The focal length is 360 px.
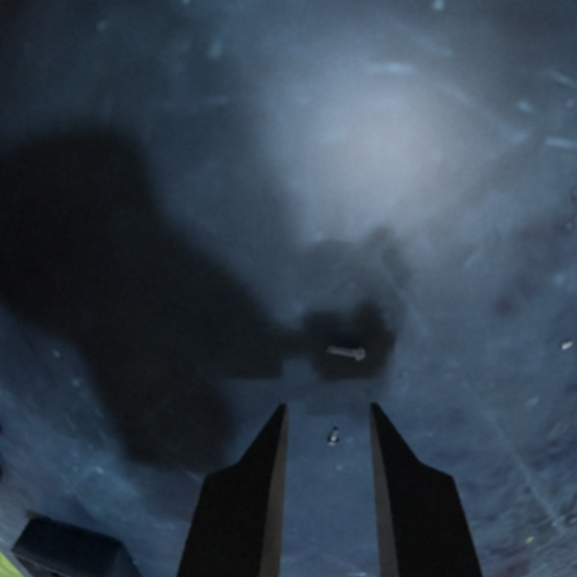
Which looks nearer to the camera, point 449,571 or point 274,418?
point 449,571

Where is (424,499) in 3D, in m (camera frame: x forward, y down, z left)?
(0.050, 0.035, -0.022)

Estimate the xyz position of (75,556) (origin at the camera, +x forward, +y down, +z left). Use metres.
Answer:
(0.147, 0.151, 0.132)

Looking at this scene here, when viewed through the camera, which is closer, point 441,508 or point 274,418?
point 441,508

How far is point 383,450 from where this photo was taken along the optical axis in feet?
0.21

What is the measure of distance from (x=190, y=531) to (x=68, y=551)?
193 mm

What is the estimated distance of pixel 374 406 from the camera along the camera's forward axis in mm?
86

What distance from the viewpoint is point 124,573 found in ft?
0.52

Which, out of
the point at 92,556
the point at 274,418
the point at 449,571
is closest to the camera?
the point at 449,571

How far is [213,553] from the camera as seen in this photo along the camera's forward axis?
0.144 feet

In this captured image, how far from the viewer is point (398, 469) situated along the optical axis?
59 mm

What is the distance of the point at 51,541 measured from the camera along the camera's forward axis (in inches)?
5.99

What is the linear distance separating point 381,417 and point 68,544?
21.3cm

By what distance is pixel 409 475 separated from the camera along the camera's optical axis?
5.7 cm

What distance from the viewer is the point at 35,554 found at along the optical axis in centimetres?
13.9

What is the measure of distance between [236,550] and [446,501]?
35 mm
